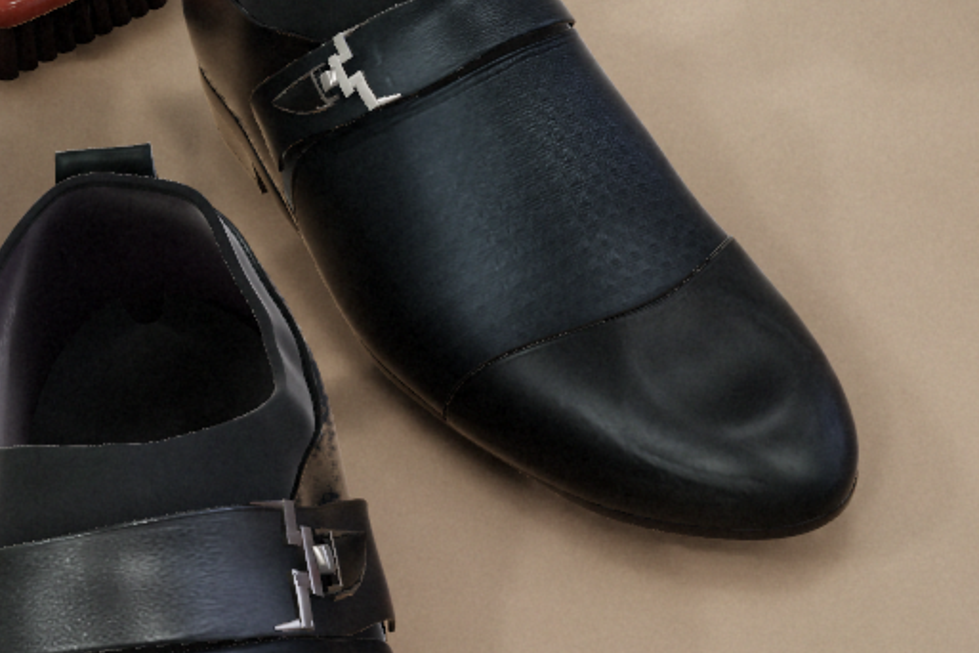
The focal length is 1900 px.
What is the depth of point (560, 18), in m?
0.514
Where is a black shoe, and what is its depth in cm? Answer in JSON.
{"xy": [529, 235], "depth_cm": 48.7}
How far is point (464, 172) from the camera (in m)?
0.496
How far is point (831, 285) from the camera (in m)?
0.542
